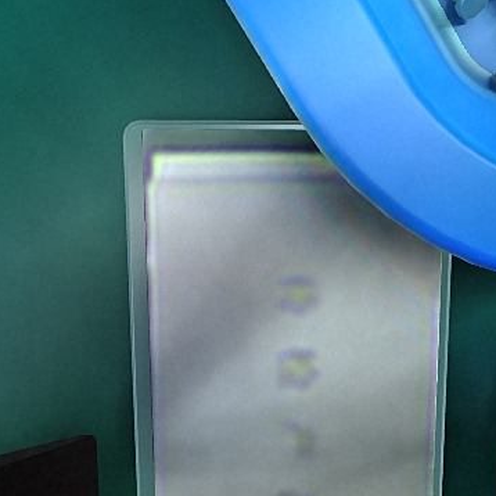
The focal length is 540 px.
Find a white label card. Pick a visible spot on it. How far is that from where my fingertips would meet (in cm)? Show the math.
Where the fingertips would meet: at (298, 470), depth ≈ 9.8 cm
White label card: at (333, 463), depth ≈ 10.4 cm
Forward = object depth − fingertip depth = 10.4 − 9.8 = 0.6 cm
Right of the fingertips ≈ 0.7 cm
Down from the fingertips ≈ 0.1 cm
Total distance = √(forward² + right² + down²) = √(0.6² + 0.7² + 0.1²) = 0.9 cm
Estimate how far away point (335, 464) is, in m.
0.10
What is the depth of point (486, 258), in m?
0.07
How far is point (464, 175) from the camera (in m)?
0.07
